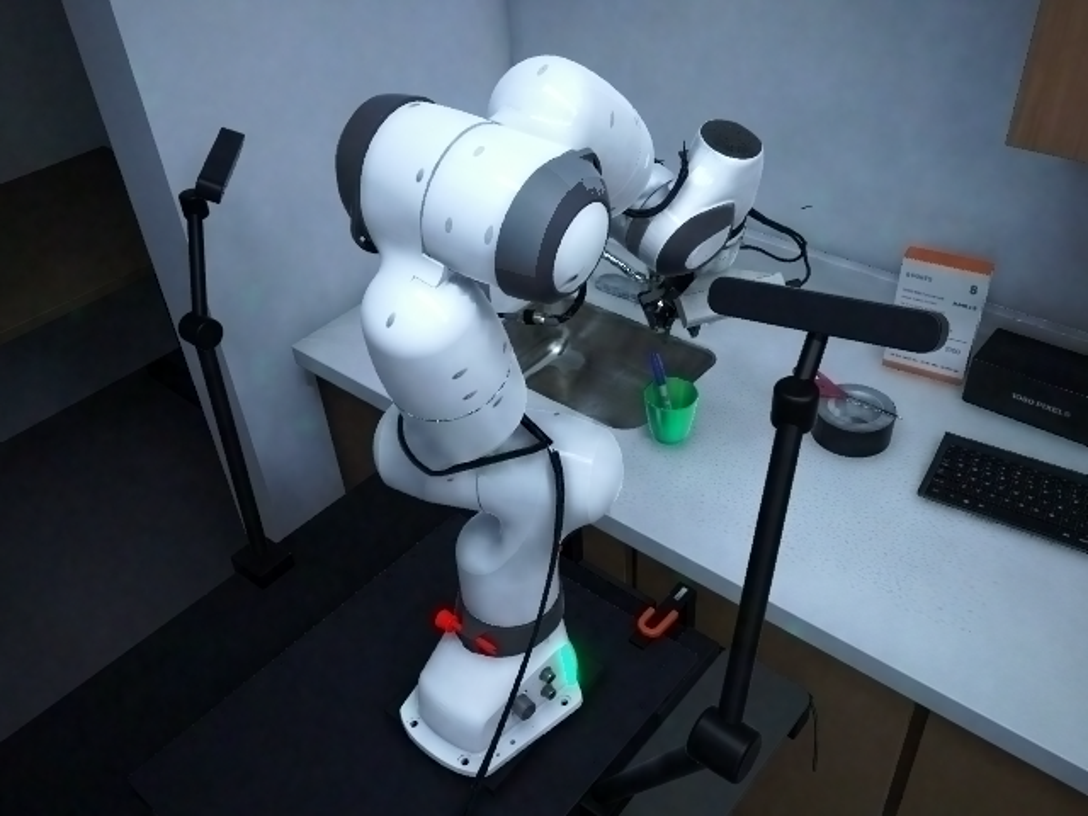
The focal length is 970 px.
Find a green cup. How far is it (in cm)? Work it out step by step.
Position in the image: (680, 391)
Opposite edges: (671, 377), (671, 444)
Size in pixels = 444 - 377 = 67 px
True size ~ 10.1 cm
Distance from the camera = focal length * true size / size in pixels = 970 * 10.1 / 67 = 146.2 cm
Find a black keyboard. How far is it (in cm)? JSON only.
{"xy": [985, 495], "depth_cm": 130.0}
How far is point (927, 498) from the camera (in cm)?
131.7
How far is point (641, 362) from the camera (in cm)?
174.1
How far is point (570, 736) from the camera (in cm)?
111.0
